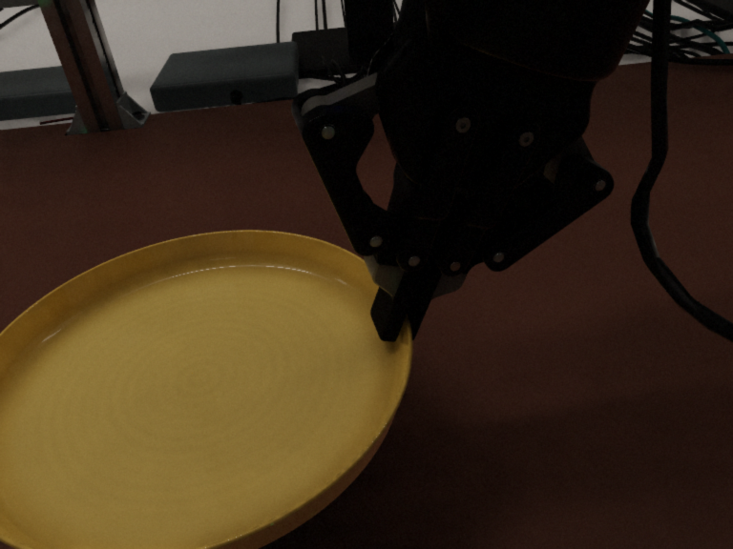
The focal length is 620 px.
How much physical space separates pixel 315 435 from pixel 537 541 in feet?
0.348

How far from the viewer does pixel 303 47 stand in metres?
0.859

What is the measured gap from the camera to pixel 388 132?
0.215 m

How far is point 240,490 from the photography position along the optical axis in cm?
22.0

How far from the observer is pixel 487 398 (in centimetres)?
32.3

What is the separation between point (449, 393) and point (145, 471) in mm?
160

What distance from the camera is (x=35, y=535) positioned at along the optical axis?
0.692 feet

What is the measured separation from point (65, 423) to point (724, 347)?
330 mm

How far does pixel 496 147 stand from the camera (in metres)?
0.222

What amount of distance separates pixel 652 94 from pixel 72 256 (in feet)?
1.347

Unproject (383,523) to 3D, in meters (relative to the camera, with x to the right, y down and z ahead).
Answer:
(0.007, 0.109, 0.271)

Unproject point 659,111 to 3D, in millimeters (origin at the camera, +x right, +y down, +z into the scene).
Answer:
(100, -55, 211)

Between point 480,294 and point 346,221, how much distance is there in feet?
0.622

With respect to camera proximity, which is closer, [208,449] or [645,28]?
[208,449]

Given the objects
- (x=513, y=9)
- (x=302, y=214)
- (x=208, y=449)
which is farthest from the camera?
(x=302, y=214)

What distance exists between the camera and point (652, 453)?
28.9 centimetres

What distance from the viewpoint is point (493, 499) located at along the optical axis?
0.276 meters

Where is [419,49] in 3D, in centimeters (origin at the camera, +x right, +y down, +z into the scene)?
(1.7, -7.1, 19.5)

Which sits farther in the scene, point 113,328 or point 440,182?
point 113,328

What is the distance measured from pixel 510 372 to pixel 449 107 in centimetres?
17.7

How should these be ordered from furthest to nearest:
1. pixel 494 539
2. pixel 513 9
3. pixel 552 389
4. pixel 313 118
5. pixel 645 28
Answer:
pixel 645 28 > pixel 552 389 > pixel 494 539 > pixel 313 118 > pixel 513 9

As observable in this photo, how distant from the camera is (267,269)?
1.077ft

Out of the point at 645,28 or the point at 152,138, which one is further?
the point at 645,28
